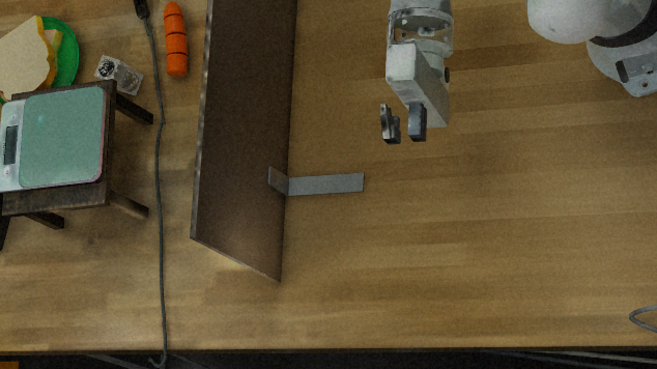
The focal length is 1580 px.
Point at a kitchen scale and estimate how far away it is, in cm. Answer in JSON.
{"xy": [27, 150], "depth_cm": 249.2}
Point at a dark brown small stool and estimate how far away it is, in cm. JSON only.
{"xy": [89, 198], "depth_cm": 244.2}
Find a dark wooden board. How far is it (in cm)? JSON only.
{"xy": [236, 225], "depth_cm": 228.3}
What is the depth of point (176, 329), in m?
2.474
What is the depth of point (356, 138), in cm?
242.0
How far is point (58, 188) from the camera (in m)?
2.476
